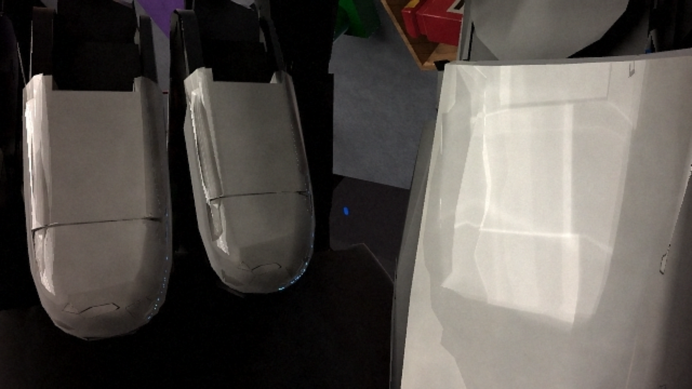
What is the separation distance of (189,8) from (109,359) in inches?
2.67

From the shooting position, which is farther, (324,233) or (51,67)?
(324,233)

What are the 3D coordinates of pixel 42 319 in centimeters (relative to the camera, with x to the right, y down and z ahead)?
(-5.0, 2.1, 8.6)

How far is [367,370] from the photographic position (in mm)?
89

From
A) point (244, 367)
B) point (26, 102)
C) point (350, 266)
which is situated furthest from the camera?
point (350, 266)

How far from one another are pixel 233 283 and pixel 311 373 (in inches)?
1.08

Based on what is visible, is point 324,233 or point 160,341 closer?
point 160,341

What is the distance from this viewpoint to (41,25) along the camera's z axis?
71 millimetres

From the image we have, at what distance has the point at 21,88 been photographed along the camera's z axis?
0.274ft

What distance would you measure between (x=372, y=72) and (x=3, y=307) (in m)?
0.26

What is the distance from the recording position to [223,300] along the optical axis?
0.10m

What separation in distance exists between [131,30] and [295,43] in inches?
1.73

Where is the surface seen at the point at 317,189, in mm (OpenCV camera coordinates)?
(-7, -1, 123)

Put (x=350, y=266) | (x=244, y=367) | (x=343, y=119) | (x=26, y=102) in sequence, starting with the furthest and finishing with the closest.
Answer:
(x=343, y=119) → (x=350, y=266) → (x=244, y=367) → (x=26, y=102)

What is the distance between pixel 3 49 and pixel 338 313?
0.07m

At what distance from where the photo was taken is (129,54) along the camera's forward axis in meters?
0.08

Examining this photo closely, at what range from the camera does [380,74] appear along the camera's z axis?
315mm

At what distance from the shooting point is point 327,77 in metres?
0.12

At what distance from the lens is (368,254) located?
0.12 meters

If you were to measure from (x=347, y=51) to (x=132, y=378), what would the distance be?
26.8cm

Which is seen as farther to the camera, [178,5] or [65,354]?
[178,5]

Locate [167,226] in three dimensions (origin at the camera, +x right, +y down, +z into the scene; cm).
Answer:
(-2.2, 0.4, 6.3)

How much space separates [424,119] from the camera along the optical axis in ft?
1.06
